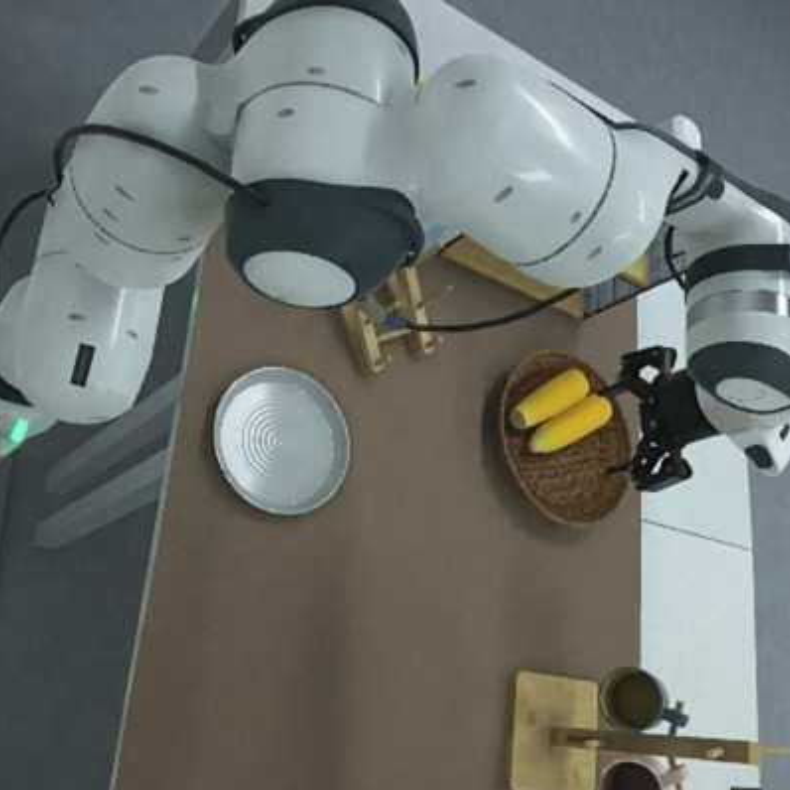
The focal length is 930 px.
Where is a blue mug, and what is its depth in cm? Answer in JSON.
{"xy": [636, 691], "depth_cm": 124.5}
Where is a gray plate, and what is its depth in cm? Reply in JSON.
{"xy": [270, 469], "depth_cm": 114.5}
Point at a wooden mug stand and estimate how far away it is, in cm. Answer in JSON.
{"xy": [558, 753], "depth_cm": 131.4}
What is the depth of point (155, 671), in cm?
101.4
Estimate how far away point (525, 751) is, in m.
1.279
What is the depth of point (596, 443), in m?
1.510
